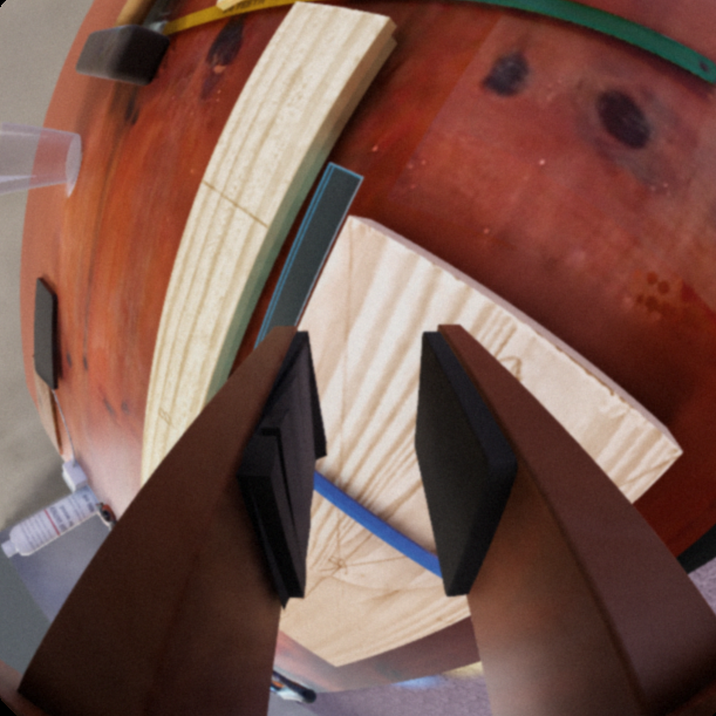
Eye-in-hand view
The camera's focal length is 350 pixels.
- Camera distance of the black phone at (46, 370)? Answer in a sentence.
- Its depth is about 358 millimeters.
- What depth does the camera see the sledge hammer at (127, 50) at? Answer in a sentence.
- It's 119 millimeters away.
- Please give distance of the long pale wooden slat at (251, 172) from the blue pencil at (343, 505). Tell me briefly.
- Roughly 139 millimeters.
- Would you say the blue pencil at (343, 505) lies more than 80 millimeters from where the camera is?
- Yes.
- What distance separates the clear plastic cup at (19, 165) from the camera? Tell me briefly.
- 162 millimeters, roughly.
- What is the depth value of the spot at (226, 9)? Answer in a sentence.
- It's 116 millimeters away.
- Need to know the nearer one: the spot at (184, 361) or the long pale wooden slat at (251, 172). Tell me briefly.
- The long pale wooden slat at (251, 172), it seems.
- What's the camera's distance to the spot at (298, 29)? Tell me briefly.
- Maybe 90 millimeters.
